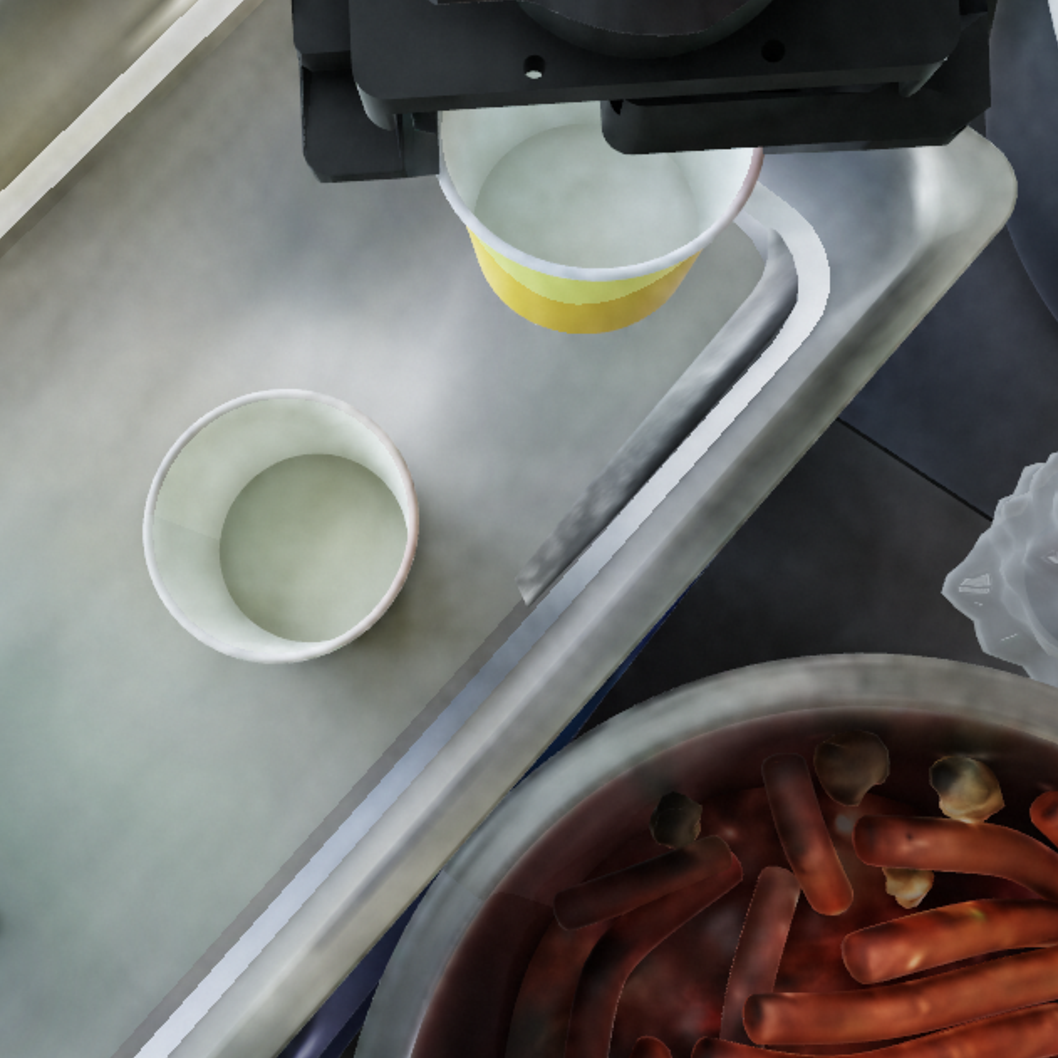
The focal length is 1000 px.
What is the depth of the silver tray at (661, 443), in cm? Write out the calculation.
True size ≈ 15.2 cm
Opposite edges: (561, 573), (791, 254)
Apparent size = √((791 - 561)² + (573 - 254)²) = 393 px
Depth = focal length · true size / apparent size = 1000 · 15.2 / 393 = 38.7 cm
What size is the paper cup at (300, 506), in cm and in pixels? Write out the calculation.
True size ≈ 8.8 cm
Opposite edges: (182, 625), (380, 427)
Apparent size = √((380 - 182)² + (625 - 427)²) = 280 px
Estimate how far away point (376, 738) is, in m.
0.362
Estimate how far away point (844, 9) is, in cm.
16.7
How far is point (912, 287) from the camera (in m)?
0.311
